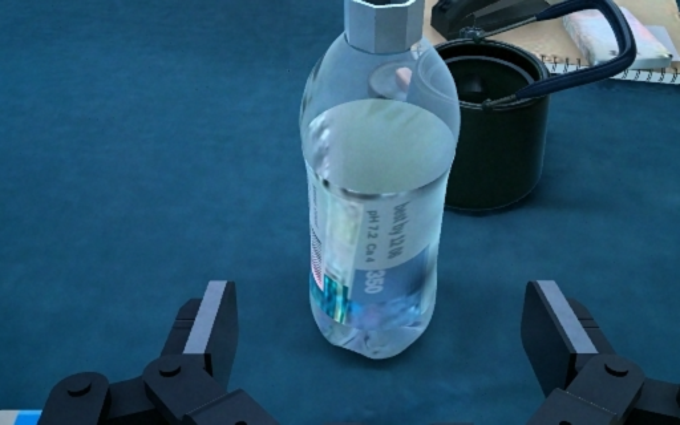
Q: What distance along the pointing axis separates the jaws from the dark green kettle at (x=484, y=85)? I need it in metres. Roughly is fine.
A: The dark green kettle at (x=484, y=85) is 0.22 m ahead.
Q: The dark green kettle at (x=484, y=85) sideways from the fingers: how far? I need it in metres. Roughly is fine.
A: My estimate is 0.08 m to the right.
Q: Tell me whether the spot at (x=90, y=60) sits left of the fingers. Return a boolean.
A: True
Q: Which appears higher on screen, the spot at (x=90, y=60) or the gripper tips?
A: In the image, the spot at (x=90, y=60) appears higher than the gripper tips.
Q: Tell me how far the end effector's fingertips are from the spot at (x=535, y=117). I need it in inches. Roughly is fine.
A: Approximately 7 in.
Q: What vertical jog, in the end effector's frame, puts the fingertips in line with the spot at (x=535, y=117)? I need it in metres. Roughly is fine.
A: In the end effector's frame, the vertical correction needed to align with the spot at (x=535, y=117) is 0.01 m up.
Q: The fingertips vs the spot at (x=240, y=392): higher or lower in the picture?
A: In the picture, the fingertips appear higher than the spot at (x=240, y=392).
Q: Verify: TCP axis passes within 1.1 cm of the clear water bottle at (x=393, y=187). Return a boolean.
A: False
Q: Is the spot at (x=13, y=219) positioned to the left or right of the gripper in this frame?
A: From what I can see, left.
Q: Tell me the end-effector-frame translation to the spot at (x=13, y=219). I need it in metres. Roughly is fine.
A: Using the gripper's own axes, the move from the fingertips to the spot at (x=13, y=219) is 0.20 m to the left, 0.05 m down and 0.17 m forward.
